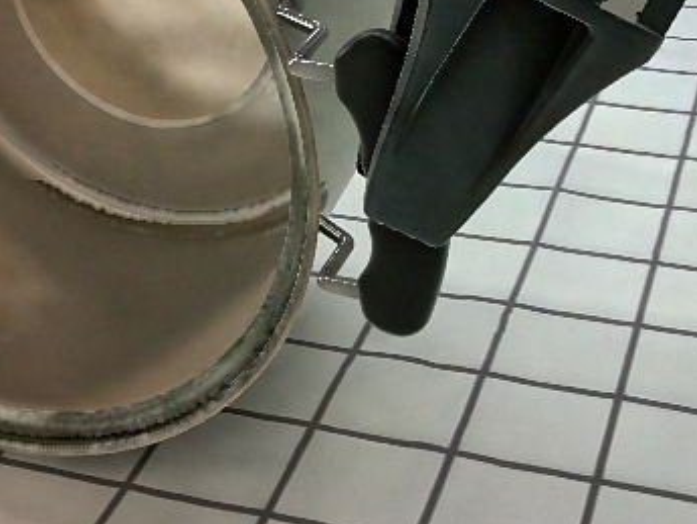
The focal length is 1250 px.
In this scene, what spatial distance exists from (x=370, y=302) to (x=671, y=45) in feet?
1.19

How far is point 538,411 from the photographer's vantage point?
1.355 ft

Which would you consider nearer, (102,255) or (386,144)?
(386,144)

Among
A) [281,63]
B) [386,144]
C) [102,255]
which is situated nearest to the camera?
[386,144]

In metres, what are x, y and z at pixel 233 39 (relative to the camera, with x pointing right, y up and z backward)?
(-0.042, 0.082, -0.462)

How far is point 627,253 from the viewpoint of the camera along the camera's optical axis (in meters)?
0.48

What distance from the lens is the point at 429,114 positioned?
0.27 metres

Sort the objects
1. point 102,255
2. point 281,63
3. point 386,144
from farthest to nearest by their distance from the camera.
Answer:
point 102,255
point 281,63
point 386,144

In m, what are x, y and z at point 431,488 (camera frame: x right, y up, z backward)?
(0.026, -0.070, -0.390)

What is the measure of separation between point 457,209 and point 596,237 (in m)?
0.22

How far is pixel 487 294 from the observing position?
1.523 feet

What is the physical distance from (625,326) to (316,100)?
15.9cm

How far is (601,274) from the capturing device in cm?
47.0

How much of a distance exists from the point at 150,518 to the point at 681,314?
0.648 feet

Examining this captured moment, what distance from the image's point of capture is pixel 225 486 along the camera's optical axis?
399 mm

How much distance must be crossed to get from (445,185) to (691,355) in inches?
7.25

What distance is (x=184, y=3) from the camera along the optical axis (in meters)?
0.46

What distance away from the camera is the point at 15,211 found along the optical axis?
0.50 meters

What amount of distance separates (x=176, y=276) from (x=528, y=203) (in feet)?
0.47

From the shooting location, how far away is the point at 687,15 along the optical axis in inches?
25.41

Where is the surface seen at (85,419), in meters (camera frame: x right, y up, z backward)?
(-0.083, -0.050, -0.412)

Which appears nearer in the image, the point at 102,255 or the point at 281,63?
the point at 281,63
